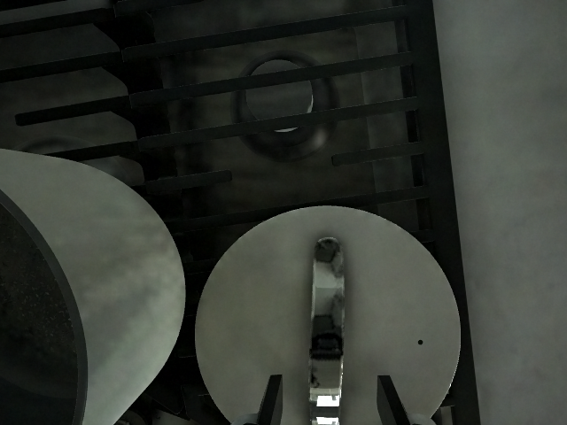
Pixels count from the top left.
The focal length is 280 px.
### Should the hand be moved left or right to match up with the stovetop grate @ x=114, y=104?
left

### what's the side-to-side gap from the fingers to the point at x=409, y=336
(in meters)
0.061 meters to the right

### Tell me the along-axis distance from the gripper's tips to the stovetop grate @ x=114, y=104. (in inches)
2.6 inches

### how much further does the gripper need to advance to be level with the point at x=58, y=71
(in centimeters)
6.8 centimeters

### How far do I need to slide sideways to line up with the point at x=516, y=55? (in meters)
0.177 meters to the right

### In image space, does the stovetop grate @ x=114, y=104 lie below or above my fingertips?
above

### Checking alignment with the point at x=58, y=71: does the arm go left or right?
left

